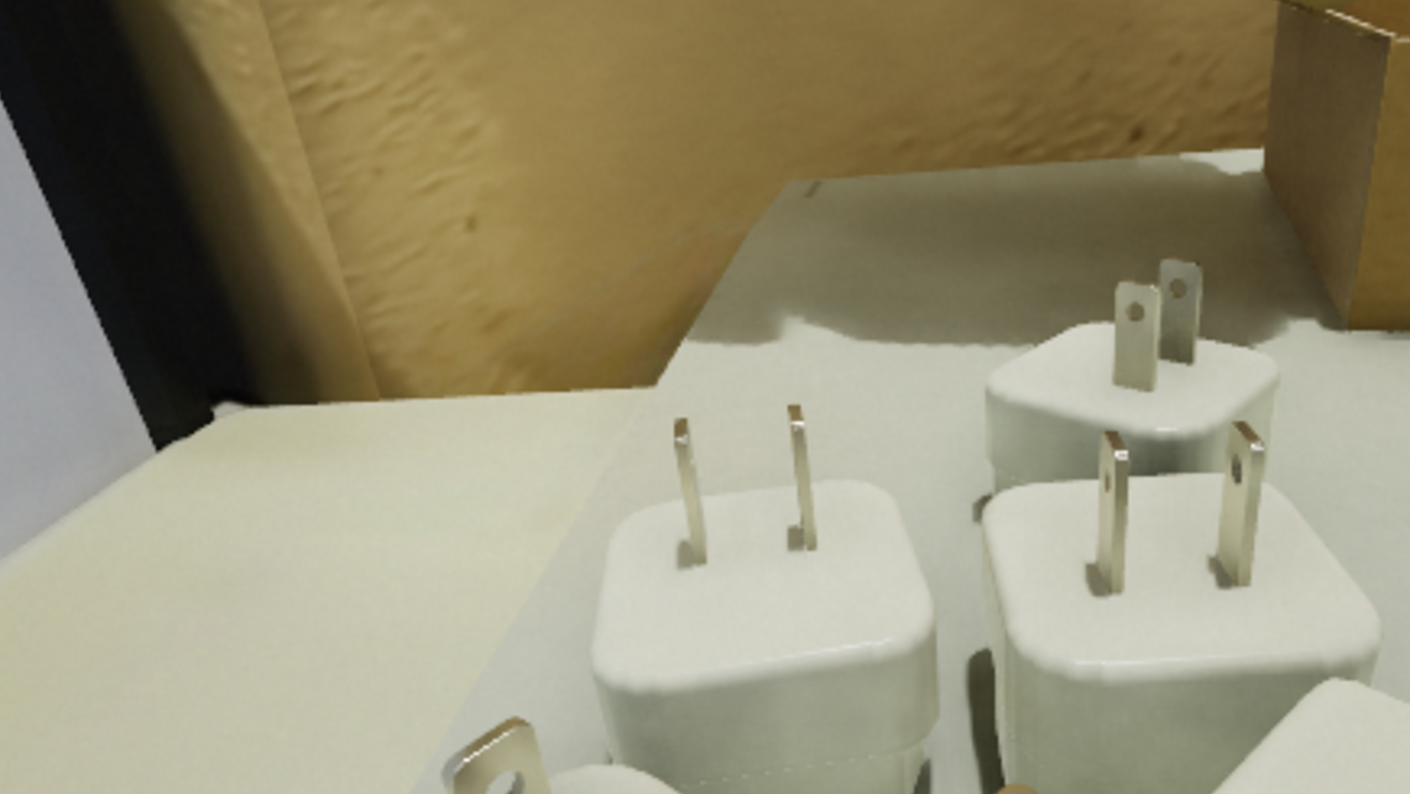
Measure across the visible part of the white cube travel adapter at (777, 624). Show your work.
Actual size: about 3.5 cm
Endpoints: (590, 646), (933, 607)
Apparent size = sqrt((933 - 590)^2 + (646 - 607)^2) = 345 px
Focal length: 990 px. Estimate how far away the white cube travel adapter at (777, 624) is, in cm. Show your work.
Depth = focal length * actual size / apparent size = 990 * 3.5 / 345 = 10.0 cm
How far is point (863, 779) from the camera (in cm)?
10.2
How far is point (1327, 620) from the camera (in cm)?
9.4
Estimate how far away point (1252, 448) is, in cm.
9.3
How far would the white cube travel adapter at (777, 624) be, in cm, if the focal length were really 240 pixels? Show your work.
Depth = focal length * actual size / apparent size = 240 * 3.5 / 345 = 2.4 cm
